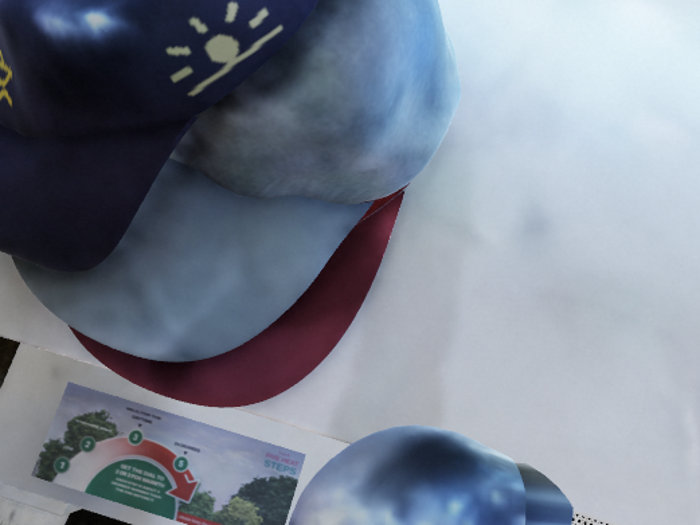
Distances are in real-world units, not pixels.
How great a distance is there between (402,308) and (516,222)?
90 millimetres

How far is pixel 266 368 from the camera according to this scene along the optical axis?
0.365 meters

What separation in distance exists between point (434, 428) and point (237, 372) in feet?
0.688

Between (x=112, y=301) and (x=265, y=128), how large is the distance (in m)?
0.125

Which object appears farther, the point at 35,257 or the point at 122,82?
the point at 35,257

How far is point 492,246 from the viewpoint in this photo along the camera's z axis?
0.394m

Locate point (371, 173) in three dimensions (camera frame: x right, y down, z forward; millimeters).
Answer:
(11, -44, 321)

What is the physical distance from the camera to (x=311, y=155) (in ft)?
0.985

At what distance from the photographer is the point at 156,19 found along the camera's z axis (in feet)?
0.797

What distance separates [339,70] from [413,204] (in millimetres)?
140

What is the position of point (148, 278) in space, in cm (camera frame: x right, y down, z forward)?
(-10.5, 0.8, 33.4)

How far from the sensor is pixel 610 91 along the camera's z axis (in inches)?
16.64

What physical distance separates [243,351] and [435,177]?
15.8cm

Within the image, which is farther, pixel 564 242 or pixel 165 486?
pixel 165 486

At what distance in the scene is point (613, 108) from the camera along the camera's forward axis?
1.378ft

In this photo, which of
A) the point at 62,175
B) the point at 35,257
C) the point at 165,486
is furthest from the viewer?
the point at 165,486

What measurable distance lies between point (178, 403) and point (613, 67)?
0.411 m

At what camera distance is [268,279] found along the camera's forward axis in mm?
354

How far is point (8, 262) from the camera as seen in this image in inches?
14.78

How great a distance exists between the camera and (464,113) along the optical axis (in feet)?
1.357

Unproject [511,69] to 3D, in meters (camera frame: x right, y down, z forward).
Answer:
(0.106, -0.127, 0.423)

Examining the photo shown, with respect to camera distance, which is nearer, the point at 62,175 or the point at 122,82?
the point at 122,82

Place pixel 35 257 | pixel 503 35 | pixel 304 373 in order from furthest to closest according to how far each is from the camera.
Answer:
pixel 503 35 > pixel 304 373 > pixel 35 257
